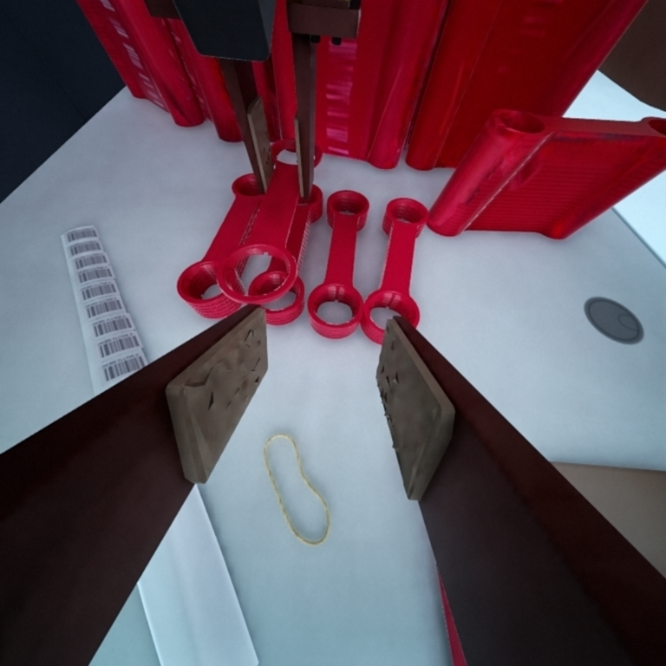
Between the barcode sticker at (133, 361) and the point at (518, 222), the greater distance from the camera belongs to the point at (518, 222).
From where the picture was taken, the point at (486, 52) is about 18.7 centimetres away.
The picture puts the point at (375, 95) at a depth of 21.3 centimetres.
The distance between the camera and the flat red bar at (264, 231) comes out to 11.9 centimetres.
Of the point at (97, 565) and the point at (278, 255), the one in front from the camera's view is the point at (97, 565).
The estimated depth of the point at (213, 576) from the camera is 9.9 centimetres.
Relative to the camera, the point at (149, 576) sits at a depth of 9.7 centimetres.
